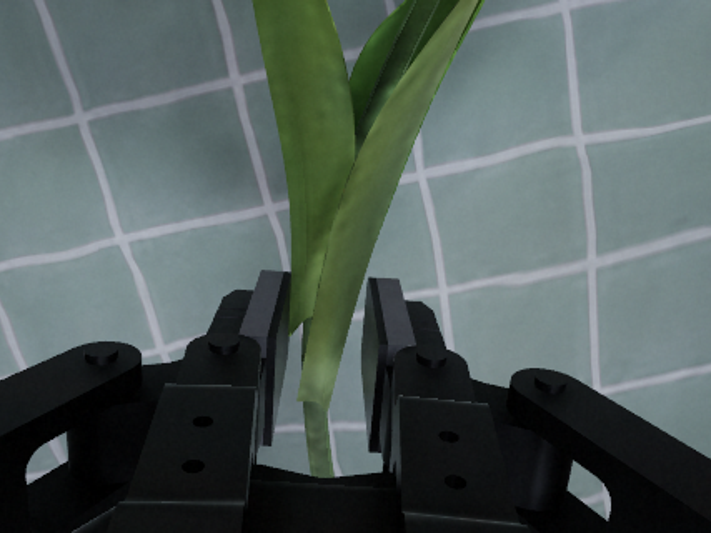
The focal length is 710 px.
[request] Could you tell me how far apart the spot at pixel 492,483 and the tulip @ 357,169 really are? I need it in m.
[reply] 0.074 metres.
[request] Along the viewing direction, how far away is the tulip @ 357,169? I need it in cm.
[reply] 13.7 centimetres.
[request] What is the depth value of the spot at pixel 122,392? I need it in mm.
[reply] 106 millimetres.
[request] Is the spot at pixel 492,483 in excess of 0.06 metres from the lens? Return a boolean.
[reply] True
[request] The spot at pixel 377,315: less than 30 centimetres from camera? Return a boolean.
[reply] True
